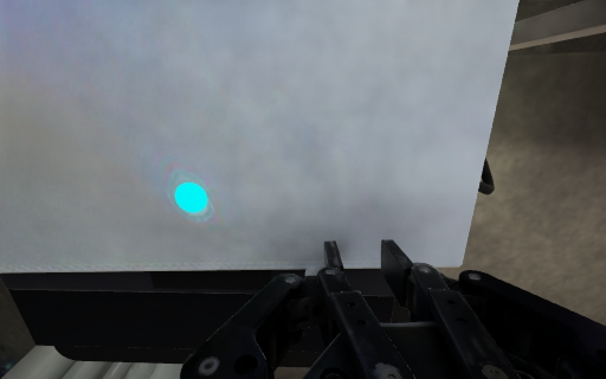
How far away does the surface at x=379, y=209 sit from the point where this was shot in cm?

19.0 centimeters

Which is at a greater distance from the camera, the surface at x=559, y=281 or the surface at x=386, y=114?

the surface at x=559, y=281

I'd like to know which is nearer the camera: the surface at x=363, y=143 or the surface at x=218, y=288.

the surface at x=363, y=143

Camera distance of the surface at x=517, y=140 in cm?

114.3 centimeters

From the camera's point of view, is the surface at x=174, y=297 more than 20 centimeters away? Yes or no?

yes

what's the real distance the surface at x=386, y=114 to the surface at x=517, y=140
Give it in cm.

132.9 centimeters

